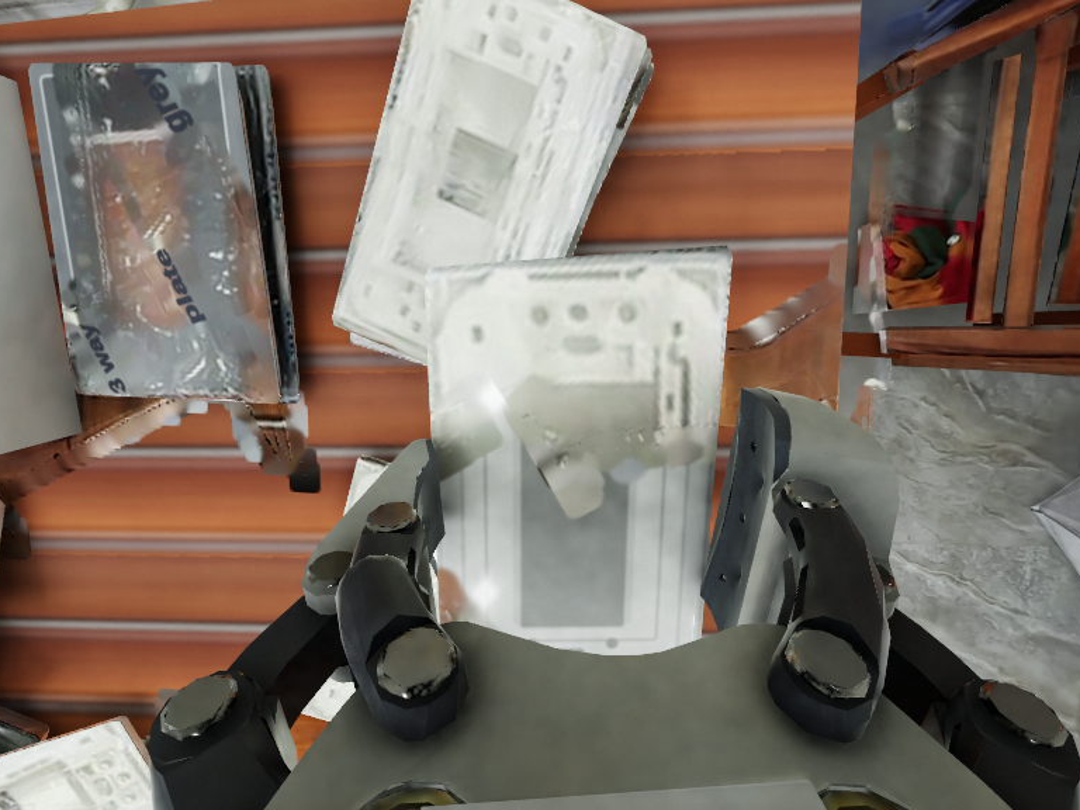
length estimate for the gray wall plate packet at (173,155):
12.4 centimeters
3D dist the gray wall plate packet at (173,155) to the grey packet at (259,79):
4.4 centimeters
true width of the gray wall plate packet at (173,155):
8.4 centimeters
